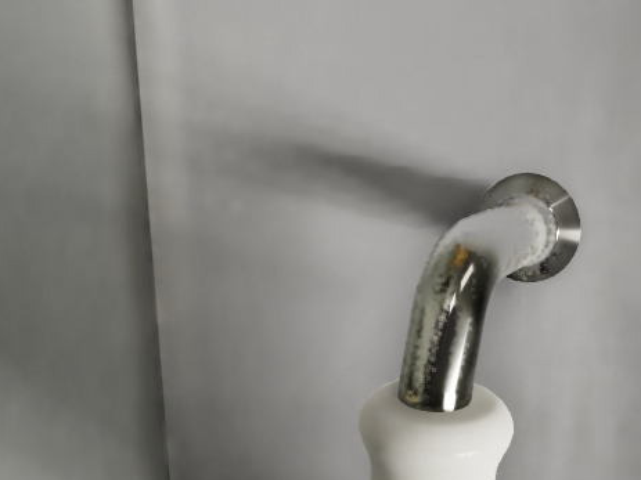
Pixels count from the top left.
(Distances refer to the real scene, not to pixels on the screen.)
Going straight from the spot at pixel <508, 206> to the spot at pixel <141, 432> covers 9.5 cm.
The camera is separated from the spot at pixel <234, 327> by 12.9 cm.
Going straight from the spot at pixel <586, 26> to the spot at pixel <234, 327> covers 7.1 cm.
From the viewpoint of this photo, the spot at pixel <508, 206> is 9.0 cm away.
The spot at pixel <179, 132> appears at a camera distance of 12.8 cm.
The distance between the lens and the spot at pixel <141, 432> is 15.2 cm.
